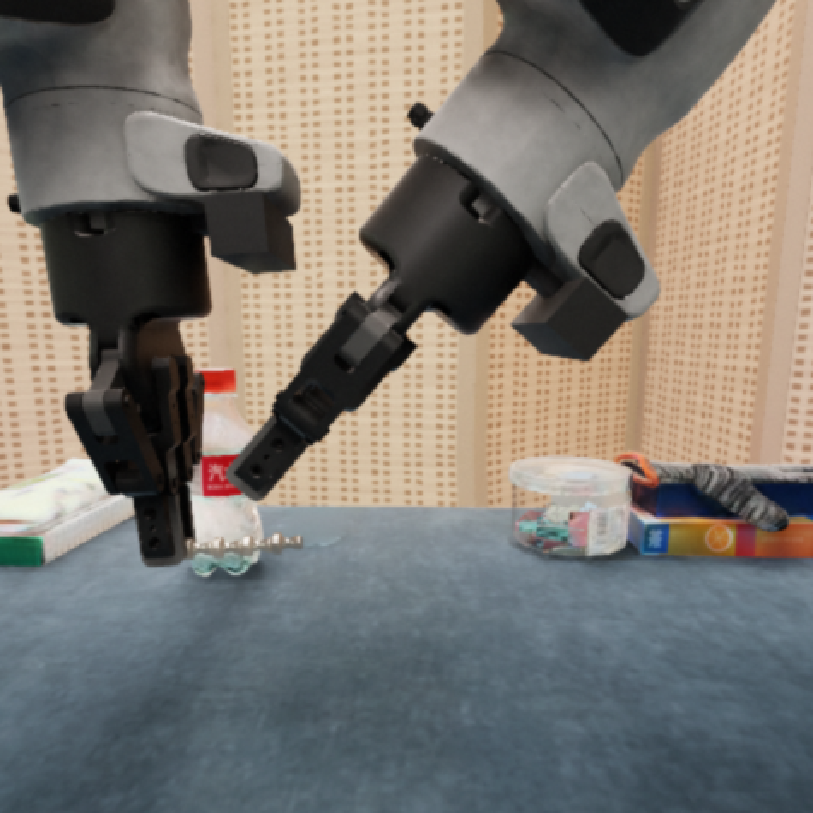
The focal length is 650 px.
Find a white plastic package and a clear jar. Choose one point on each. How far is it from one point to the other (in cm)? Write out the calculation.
White plastic package: pixel (26, 500), depth ≈ 56.0 cm
Clear jar: pixel (557, 536), depth ≈ 52.9 cm
Offset in the image plane ≈ 45.3 cm
Depth offset = 56.0 - 52.9 = 3.1 cm
Distance = √(offset in the image plane² + depth offset²) = √(45.3² + 3.1²) = 45.4 cm
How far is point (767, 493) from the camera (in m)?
0.538
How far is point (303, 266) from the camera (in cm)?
122.7
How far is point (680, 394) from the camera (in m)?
1.328
